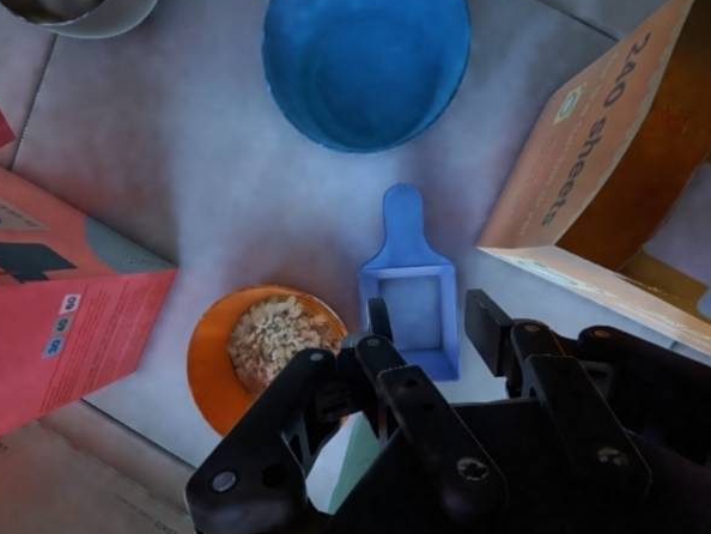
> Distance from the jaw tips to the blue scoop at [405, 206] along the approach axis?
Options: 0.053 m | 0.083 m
0.083 m
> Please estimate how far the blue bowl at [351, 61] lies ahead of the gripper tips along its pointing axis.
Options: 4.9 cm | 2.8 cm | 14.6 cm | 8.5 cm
14.6 cm
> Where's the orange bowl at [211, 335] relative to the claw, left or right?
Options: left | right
left
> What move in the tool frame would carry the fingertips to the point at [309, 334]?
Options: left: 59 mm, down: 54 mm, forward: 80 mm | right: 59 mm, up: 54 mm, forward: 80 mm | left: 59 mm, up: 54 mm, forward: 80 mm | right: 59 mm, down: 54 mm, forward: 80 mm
left: 59 mm, down: 54 mm, forward: 80 mm
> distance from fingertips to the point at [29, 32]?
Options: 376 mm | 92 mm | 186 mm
376 mm
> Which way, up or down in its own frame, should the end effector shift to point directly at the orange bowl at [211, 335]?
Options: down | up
down
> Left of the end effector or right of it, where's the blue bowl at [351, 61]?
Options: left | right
left
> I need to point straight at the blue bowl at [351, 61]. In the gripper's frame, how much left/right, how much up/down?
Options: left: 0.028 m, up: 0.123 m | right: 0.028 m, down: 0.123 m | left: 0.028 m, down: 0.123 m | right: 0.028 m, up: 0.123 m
left: 0.028 m, up: 0.123 m
